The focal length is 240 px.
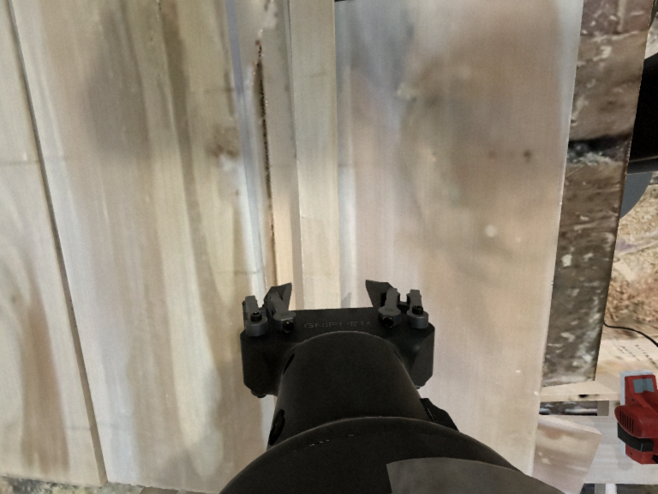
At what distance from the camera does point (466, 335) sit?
10.22 inches

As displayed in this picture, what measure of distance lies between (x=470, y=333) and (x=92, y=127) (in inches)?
17.24

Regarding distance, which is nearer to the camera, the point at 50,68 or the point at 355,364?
the point at 355,364

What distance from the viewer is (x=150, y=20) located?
8.62 inches

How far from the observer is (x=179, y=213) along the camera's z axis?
0.246 meters

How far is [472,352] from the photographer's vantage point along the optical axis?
10.31 inches

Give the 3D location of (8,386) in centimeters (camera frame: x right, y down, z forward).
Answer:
(-40.1, 17.4, 30.5)

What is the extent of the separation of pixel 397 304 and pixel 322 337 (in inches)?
3.52

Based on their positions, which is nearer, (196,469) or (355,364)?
(355,364)

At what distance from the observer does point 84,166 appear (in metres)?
0.248

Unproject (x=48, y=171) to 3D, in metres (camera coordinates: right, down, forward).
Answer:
(-0.292, -0.078, 0.254)

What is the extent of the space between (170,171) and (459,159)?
281 mm

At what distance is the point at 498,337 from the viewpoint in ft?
0.843

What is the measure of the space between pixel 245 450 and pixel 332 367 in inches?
12.20

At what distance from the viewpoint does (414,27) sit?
21.9 centimetres

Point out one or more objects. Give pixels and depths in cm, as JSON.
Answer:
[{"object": "long narrow pale wooden strip", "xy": [319, 234], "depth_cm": 22.5}]

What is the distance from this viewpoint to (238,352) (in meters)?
0.264

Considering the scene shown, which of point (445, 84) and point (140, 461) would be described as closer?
point (445, 84)
